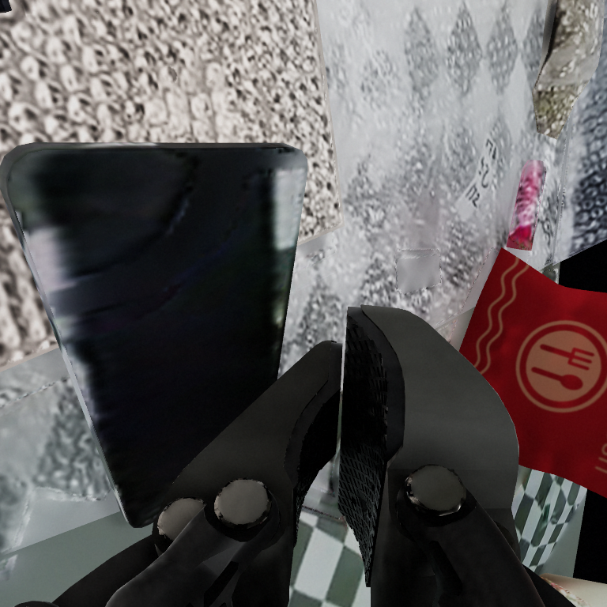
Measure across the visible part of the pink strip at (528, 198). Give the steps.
True span: about 5.5 cm
Opposite edges: (518, 249), (536, 160)
Span in the image = sqrt((536 - 518)^2 + (249 - 160)^2) = 91 px
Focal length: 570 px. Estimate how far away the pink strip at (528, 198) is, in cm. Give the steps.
Distance = focal length * true span / span in the image = 570 * 5.5 / 91 = 34.5 cm
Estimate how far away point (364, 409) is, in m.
0.102
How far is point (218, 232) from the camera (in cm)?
17.1
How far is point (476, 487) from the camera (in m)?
0.087
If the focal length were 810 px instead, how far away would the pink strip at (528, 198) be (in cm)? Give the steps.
Distance = focal length * true span / span in the image = 810 * 5.5 / 91 = 49.0 cm
